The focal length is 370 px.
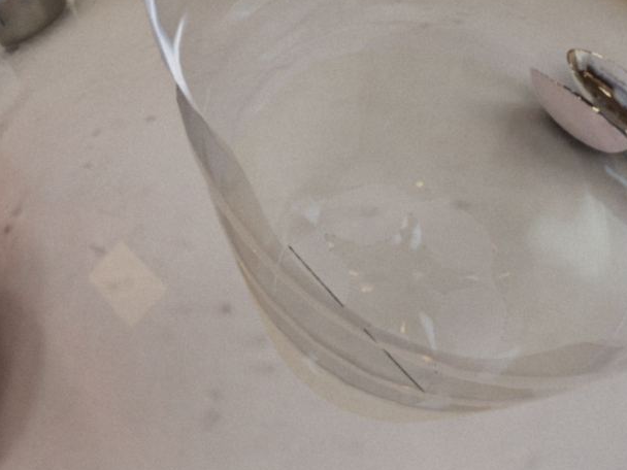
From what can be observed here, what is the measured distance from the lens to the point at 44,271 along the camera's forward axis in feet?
0.281

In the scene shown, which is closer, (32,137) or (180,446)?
(180,446)

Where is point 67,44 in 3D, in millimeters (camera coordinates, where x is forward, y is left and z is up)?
(145, 132, 98)

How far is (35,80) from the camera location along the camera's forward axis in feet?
0.432

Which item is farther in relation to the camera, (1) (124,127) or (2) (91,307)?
(1) (124,127)

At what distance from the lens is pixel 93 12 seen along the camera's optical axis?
0.161m

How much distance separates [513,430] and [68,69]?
8.26 inches

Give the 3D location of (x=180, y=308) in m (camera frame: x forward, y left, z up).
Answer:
(0.081, 0.031, -0.018)

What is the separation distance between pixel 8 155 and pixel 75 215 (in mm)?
58

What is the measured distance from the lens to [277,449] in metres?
0.066

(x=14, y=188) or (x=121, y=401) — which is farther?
(x=14, y=188)

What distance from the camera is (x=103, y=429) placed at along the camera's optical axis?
0.220 feet

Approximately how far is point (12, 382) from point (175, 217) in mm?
67

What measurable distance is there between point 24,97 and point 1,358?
12.3 centimetres

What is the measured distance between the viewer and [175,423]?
0.226 ft

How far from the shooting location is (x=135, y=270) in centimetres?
8.6

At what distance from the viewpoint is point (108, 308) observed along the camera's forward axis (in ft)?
0.266

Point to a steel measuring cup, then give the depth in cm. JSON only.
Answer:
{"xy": [29, 7], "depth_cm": 13.8}
